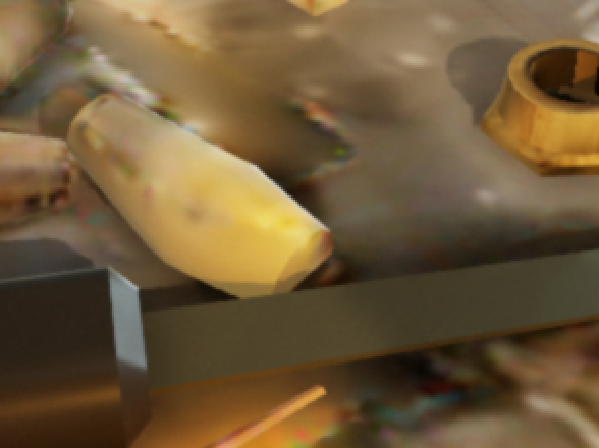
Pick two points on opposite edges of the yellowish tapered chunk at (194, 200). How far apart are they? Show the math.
Real span ≈ 1.6 cm
Endpoints: (163, 259), (221, 150)
Span in the image = √((221 - 163)² + (259 - 150)²) = 123 px
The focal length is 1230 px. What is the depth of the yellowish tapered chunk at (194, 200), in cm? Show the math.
Depth = focal length · real span / span in the image = 1230 · 1.6 / 123 = 16.0 cm
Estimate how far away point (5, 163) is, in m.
0.168
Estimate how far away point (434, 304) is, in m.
0.151
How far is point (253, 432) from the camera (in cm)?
14.1
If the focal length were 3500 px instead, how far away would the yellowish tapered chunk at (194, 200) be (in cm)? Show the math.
Depth = focal length · real span / span in the image = 3500 · 1.6 / 123 = 45.5 cm
